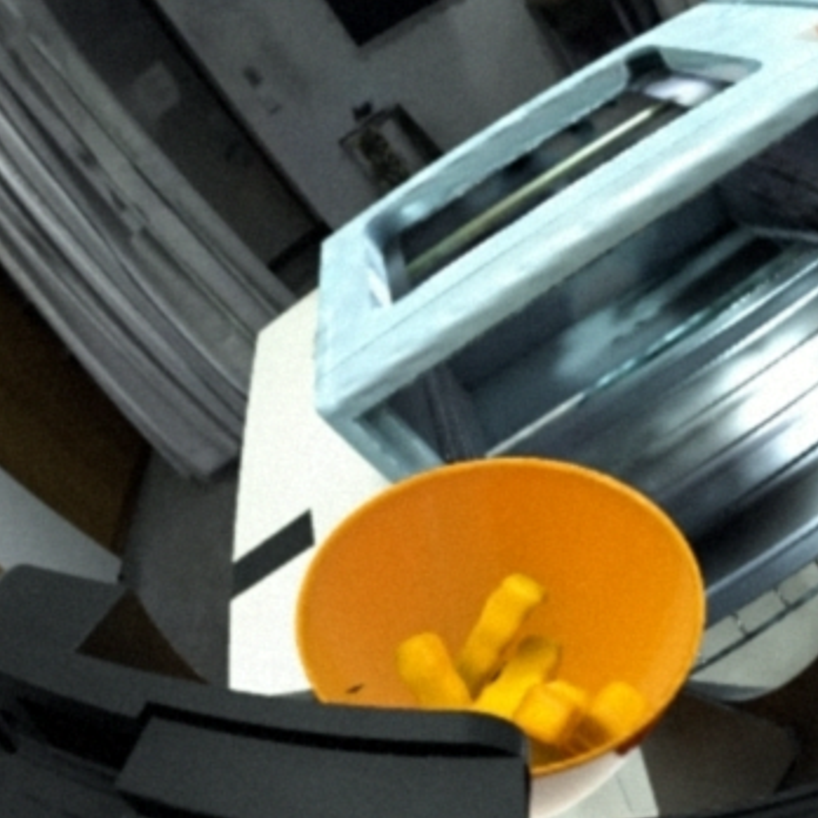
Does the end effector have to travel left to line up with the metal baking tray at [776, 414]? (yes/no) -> no
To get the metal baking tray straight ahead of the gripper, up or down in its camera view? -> up
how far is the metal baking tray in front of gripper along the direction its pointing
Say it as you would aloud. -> four inches
